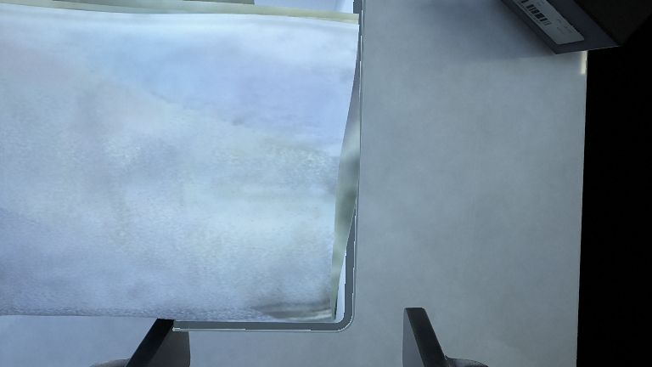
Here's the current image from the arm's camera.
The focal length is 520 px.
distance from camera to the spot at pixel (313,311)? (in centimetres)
14.5 cm
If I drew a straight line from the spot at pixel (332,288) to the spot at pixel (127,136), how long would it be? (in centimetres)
6.6 cm
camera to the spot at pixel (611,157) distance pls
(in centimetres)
118.7 cm
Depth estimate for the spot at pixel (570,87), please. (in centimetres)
30.6 cm
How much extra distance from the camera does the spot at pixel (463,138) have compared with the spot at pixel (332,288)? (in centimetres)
16.7 cm
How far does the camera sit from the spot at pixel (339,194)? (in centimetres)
13.4 cm
